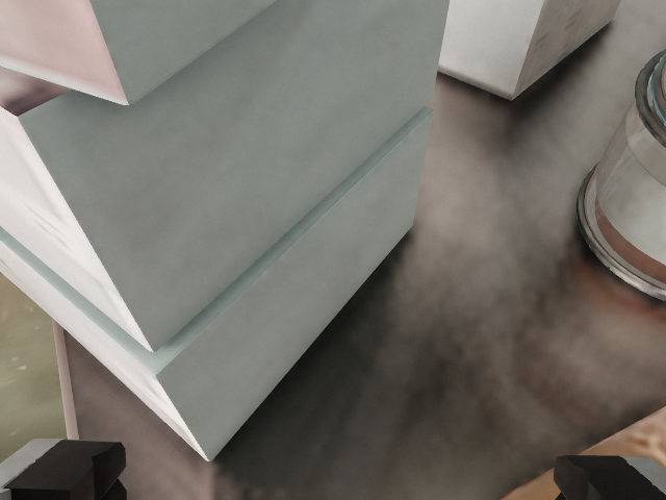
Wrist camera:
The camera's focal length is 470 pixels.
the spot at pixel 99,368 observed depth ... 18.2cm
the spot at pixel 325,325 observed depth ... 19.0cm
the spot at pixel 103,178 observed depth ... 7.8cm
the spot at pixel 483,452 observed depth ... 16.1cm
